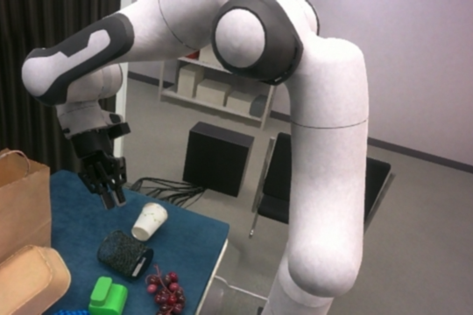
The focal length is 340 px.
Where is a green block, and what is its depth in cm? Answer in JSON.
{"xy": [107, 304], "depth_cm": 70.8}
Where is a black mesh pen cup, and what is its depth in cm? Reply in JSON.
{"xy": [141, 260], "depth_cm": 79.5}
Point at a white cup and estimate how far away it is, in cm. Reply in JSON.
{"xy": [152, 217], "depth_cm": 93.8}
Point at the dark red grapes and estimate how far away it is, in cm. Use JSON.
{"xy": [164, 291], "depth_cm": 76.0}
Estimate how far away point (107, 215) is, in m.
0.99
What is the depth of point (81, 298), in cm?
74.6
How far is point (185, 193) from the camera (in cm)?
237.9
